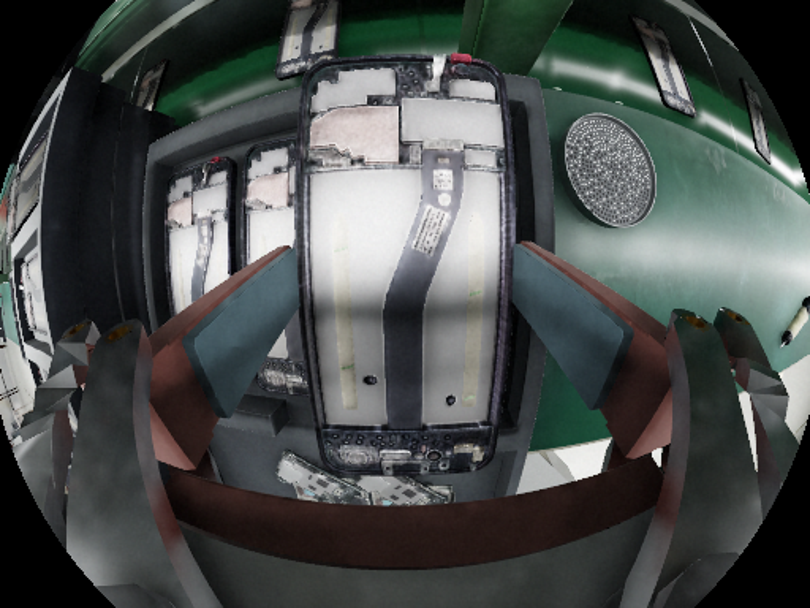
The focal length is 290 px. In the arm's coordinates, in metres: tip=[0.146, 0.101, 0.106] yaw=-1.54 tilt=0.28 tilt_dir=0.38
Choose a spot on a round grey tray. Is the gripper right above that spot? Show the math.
Round grey tray: at (616, 198)
Where the gripper would land: (414, 257)
Offset right in the image ≈ 0.193 m
Offset up in the image ≈ 0.060 m
Image right, in the arm's axes = (cos(yaw), sin(yaw)) = (cos(-1.54), sin(-1.54)) = (0.031, -1.000)
Image up, in the arm's axes = (-sin(yaw), cos(yaw)) = (1.000, 0.031)
Move = offset right * image right + offset up * image up = 0.193 * (0.031, -1.000) + 0.060 * (1.000, 0.031) = (0.066, -0.191) m
Goal = tip + move = (0.146, 0.101) + (0.066, -0.191) = (0.212, -0.090) m
Distance to move = sqrt(0.066^2 + (-0.191)^2) = 0.202 m
Lined up (within 0.02 m)? 0.202 >= 0.02, so no
